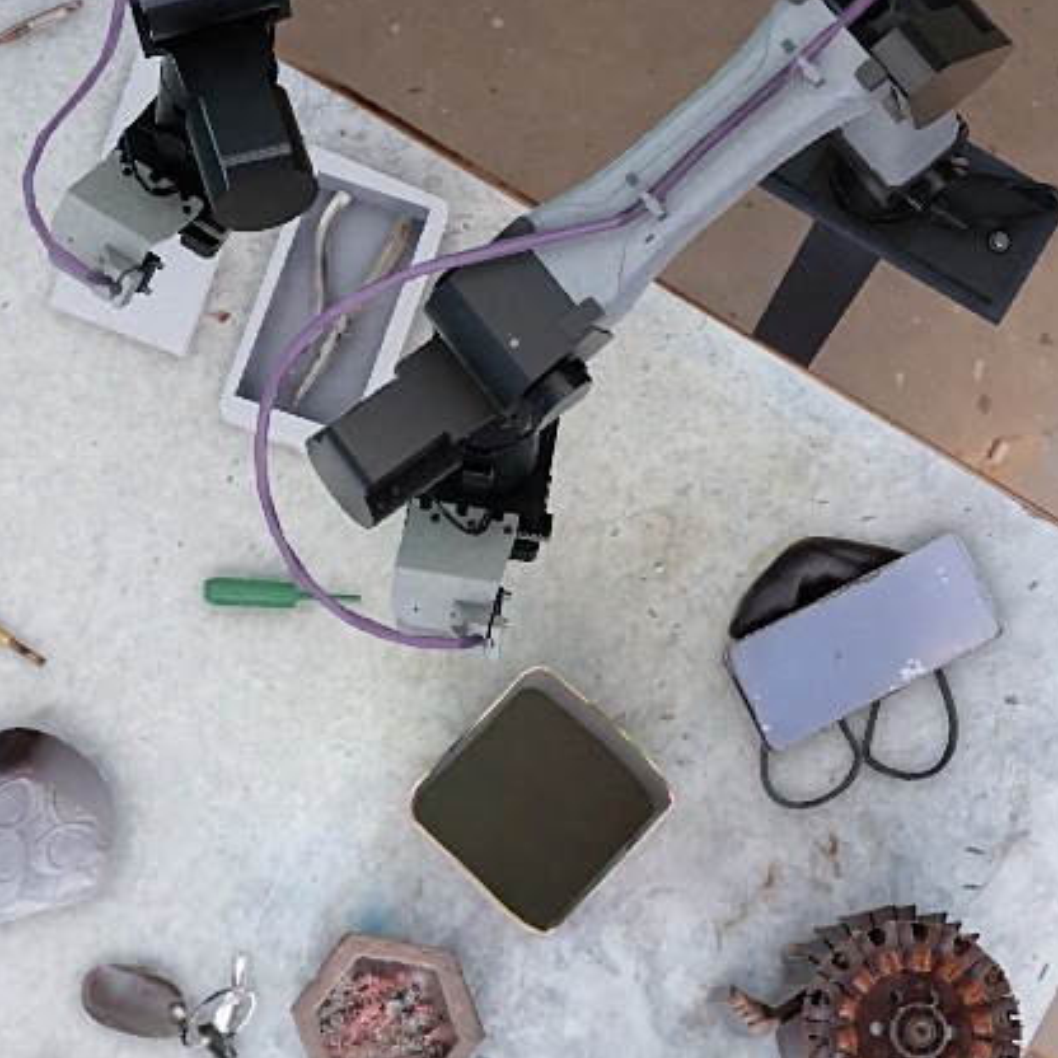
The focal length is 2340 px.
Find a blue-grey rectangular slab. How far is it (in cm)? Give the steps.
Pixel: (893, 624)
Edges: (743, 703), (981, 581)
Size in pixels = sqrt((981 - 743)^2 + (703 - 581)^2) = 267 px
True size: about 17.0 cm
Depth = focal length * true size / size in pixels = 2340 * 17.0 / 267 = 149.0 cm
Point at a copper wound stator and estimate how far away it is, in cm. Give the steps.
Pixel: (927, 1031)
Edges: (801, 1032), (1021, 1032)
Size in pixels = 1021 - 801 = 220 px
True size: about 12.4 cm
Depth = focal length * true size / size in pixels = 2340 * 12.4 / 220 = 131.9 cm
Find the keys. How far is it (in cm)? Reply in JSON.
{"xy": [138, 1000], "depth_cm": 140.3}
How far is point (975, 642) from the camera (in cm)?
145.9
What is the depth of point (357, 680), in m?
1.461
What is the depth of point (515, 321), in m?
1.123
